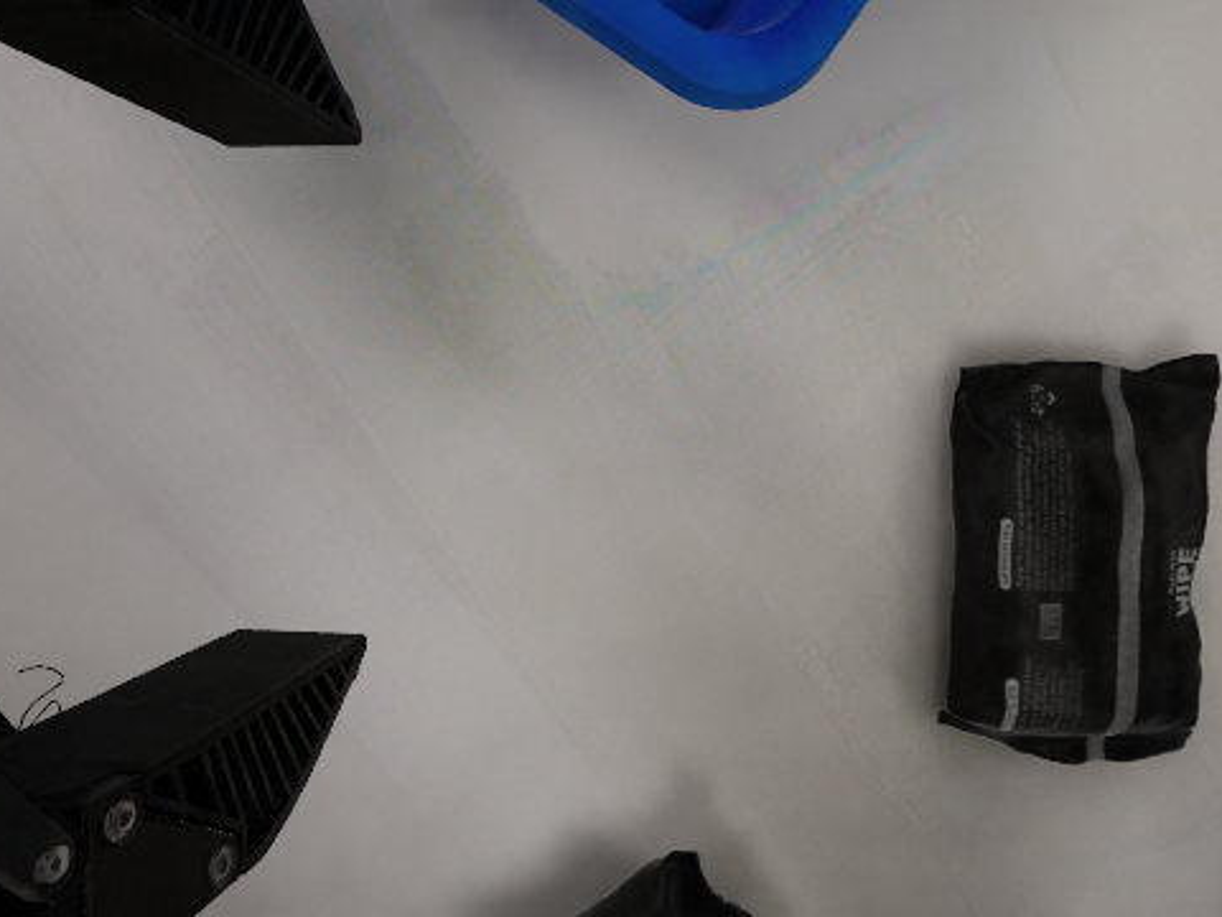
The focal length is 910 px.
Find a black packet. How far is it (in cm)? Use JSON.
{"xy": [1090, 548], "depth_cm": 28.7}
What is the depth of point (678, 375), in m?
0.294
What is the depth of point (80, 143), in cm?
25.8
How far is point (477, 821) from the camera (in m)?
0.307
